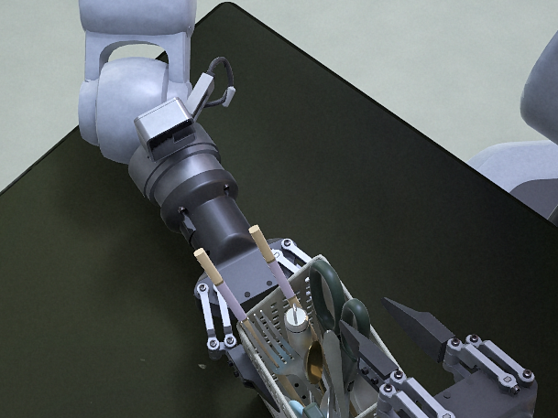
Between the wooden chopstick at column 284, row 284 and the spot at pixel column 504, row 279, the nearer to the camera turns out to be the wooden chopstick at column 284, row 284.
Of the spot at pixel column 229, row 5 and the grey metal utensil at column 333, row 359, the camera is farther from the spot at pixel column 229, row 5.
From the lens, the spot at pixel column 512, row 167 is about 156 centimeters away.
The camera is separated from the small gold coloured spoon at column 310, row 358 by 83 centimeters.
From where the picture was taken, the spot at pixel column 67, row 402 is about 94 centimeters away.
